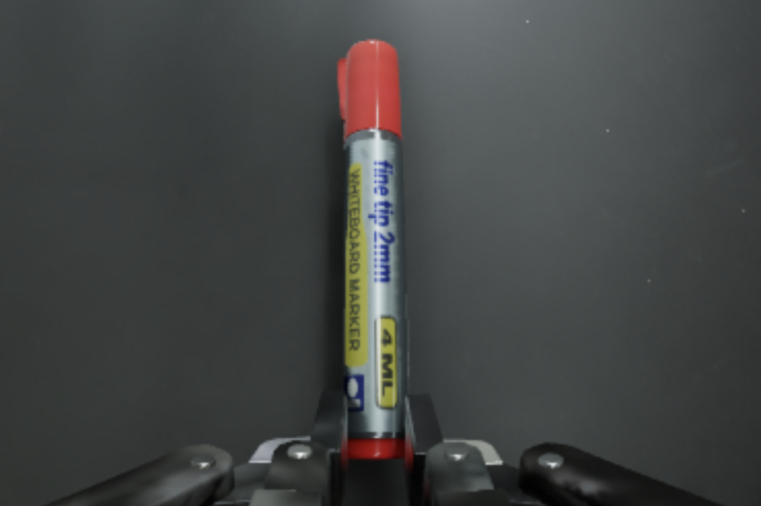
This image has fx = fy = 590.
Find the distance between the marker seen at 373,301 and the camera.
153 millimeters.
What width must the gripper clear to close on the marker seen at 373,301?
18 millimeters.
